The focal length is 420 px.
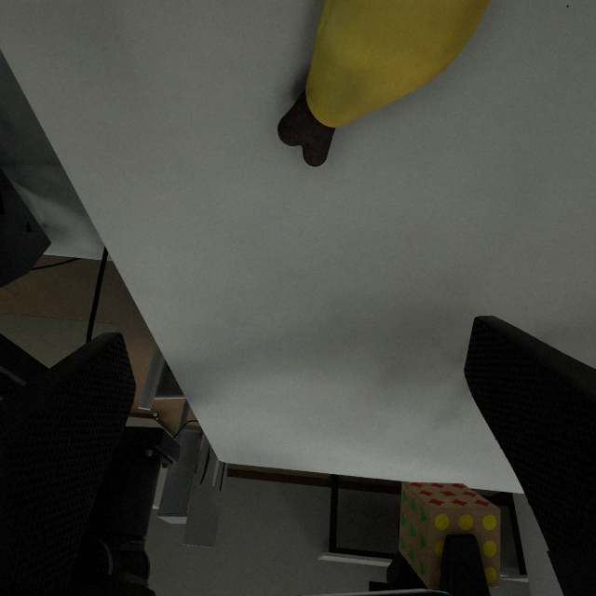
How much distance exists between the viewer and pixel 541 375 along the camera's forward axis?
0.091 m

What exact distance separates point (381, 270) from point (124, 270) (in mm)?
181

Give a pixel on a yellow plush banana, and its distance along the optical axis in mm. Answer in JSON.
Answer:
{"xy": [350, 84], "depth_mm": 142}

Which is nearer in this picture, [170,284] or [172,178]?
[172,178]

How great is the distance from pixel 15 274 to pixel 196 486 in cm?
127.5

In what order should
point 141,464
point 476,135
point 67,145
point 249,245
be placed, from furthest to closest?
point 141,464, point 249,245, point 67,145, point 476,135

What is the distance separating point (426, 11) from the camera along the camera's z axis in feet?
0.363

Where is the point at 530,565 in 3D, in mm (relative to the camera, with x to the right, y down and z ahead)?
(440, 507, 796)

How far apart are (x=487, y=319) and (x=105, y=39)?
0.178 m

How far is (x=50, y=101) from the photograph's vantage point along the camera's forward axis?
19.4 centimetres

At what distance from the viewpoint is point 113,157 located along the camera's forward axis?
8.57 inches

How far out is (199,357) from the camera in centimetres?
41.1

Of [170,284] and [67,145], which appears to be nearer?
[67,145]

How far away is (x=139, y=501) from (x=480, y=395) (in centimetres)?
45.6

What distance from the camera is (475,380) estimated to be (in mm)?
120

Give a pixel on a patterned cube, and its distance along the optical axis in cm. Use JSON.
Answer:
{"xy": [423, 546], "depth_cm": 31.0}

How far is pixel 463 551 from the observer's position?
298mm

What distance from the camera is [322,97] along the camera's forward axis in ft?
0.492

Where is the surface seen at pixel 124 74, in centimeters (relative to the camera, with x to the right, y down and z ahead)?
(-7.4, -9.6, 18.0)
